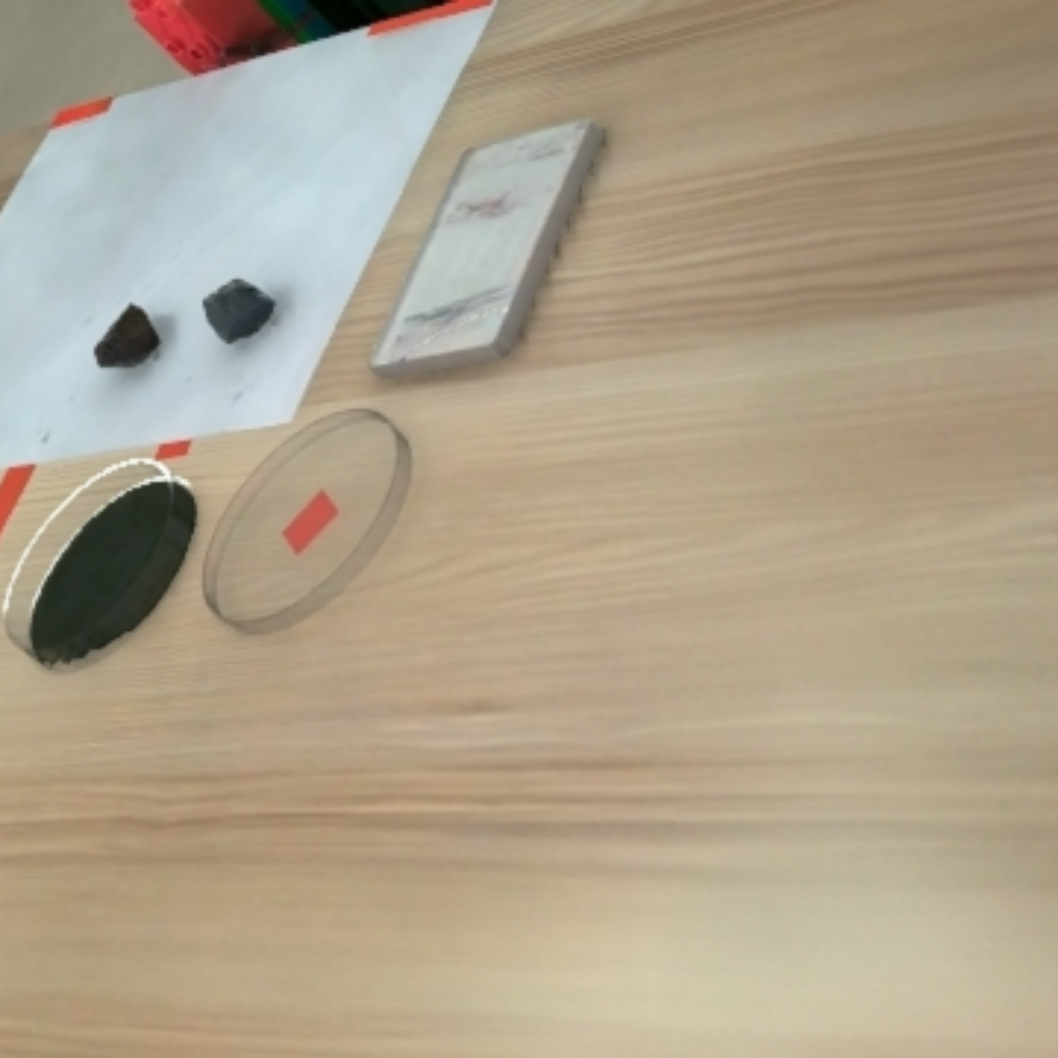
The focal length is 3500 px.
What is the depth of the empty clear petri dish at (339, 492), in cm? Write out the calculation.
Physical span ≈ 9.6 cm
Edges: (214, 615), (403, 426)
Span in pixels = √((403 − 214)² + (615 − 426)²) = 267 px
Distance = focal length × physical span ÷ span in pixels = 3500 × 9.6 ÷ 267 = 125.8 cm
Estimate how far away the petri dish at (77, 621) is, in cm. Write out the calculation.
Physical span ≈ 8.5 cm
Edges: (29, 657), (173, 476)
Span in pixels = √((173 − 29)² + (657 − 476)²) = 231 px
Distance = focal length × physical span ÷ span in pixels = 3500 × 8.5 ÷ 231 = 128.8 cm
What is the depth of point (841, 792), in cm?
96.3
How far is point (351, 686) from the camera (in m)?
1.160
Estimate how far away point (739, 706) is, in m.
1.015
